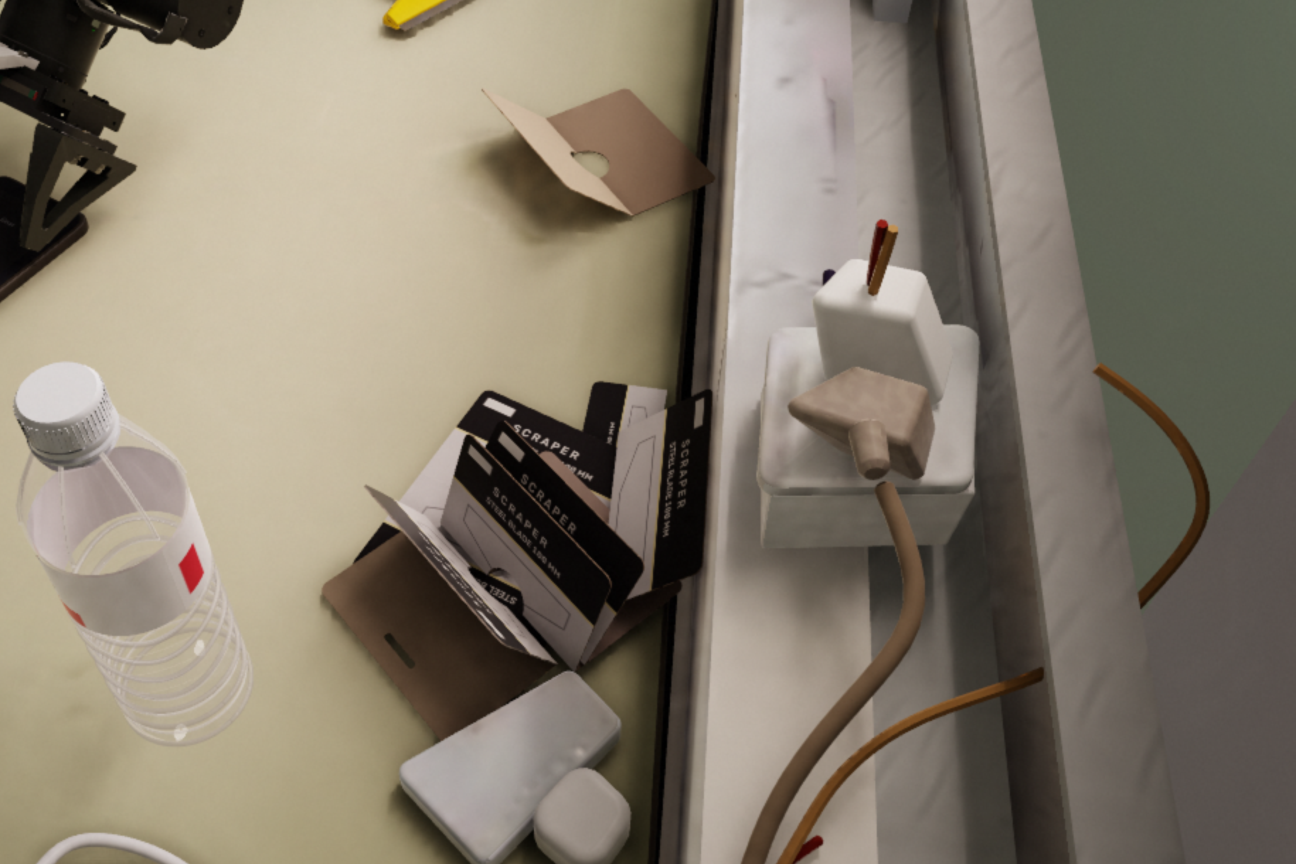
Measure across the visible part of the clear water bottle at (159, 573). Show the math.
Physical size ~ 6.2 cm
Endpoints: (72, 620), (210, 546)
Size in pixels = sqrt((210 - 72)**2 + (620 - 546)**2) = 157 px
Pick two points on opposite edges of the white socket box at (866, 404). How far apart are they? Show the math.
Physical size ~ 8.6 cm
Endpoints: (760, 401), (975, 409)
Size in pixels = sqrt((975 - 760)**2 + (409 - 401)**2) = 215 px
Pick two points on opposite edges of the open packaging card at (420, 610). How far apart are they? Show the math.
Physical size ~ 6.9 cm
Endpoints: (371, 655), (470, 566)
Size in pixels = sqrt((470 - 371)**2 + (655 - 566)**2) = 133 px
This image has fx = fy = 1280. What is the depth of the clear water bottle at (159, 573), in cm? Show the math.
Distance = focal length * physical size / size in pixels = 1280 * 6.2 / 157 = 50.5 cm
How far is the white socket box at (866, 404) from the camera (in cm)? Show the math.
Distance = focal length * physical size / size in pixels = 1280 * 8.6 / 215 = 51.2 cm
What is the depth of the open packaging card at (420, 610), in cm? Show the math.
Distance = focal length * physical size / size in pixels = 1280 * 6.9 / 133 = 66.4 cm
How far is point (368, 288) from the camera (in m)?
0.803
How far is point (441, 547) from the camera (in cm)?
65.5
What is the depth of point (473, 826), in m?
0.579
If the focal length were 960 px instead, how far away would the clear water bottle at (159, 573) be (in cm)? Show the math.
Distance = focal length * physical size / size in pixels = 960 * 6.2 / 157 = 37.9 cm
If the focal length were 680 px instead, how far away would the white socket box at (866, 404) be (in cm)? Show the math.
Distance = focal length * physical size / size in pixels = 680 * 8.6 / 215 = 27.2 cm
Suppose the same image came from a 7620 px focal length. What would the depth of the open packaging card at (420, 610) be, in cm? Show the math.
Distance = focal length * physical size / size in pixels = 7620 * 6.9 / 133 = 395.3 cm
